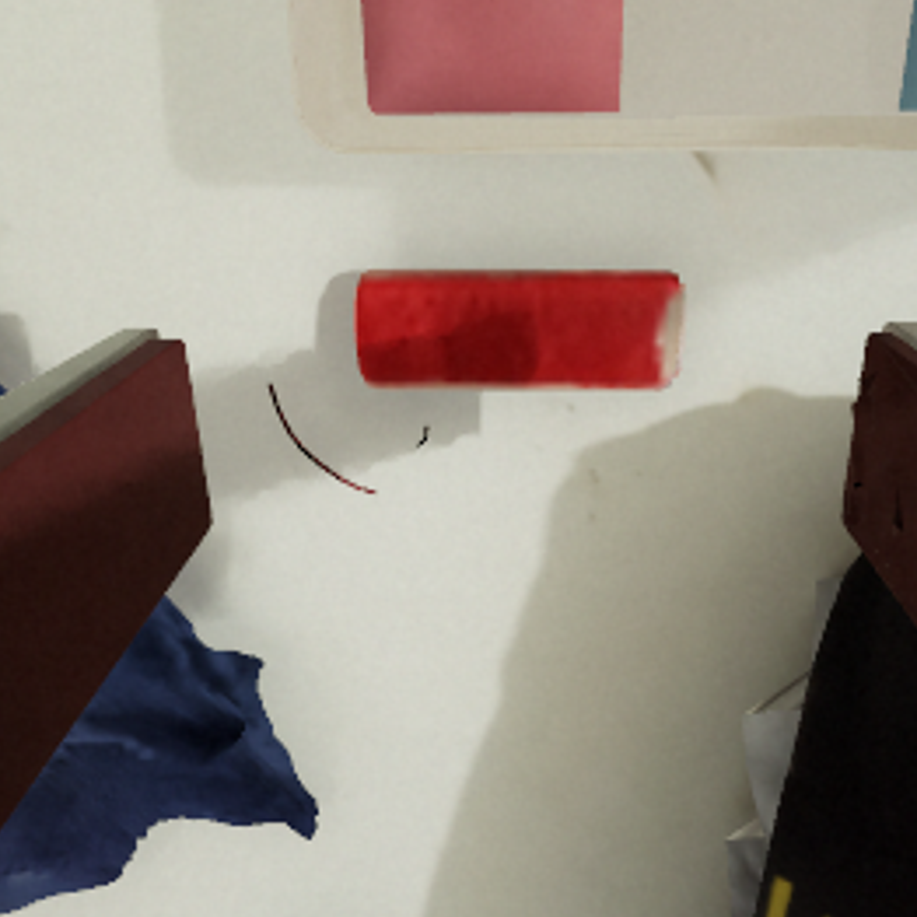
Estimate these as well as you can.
Q1. How wide is the red thread spool from the gripper's point of view?
A1. 1.9 centimeters

Q2. How much length does the red thread spool have?
A) 17.0 centimeters B) 9.3 centimeters C) 5.1 centimeters
A2. C) 5.1 centimeters

